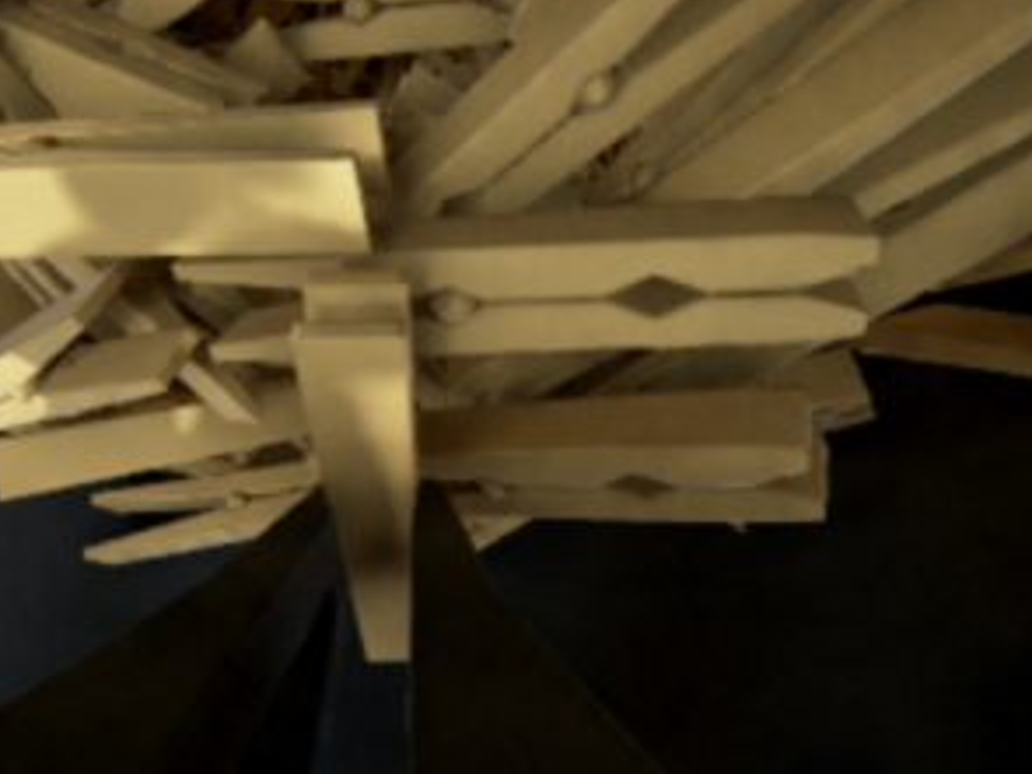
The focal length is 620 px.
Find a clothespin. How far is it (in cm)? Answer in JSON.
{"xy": [358, 379], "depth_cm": 5.9}
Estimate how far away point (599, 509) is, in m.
0.082
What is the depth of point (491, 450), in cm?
8.6
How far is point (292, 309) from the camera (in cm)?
8.8
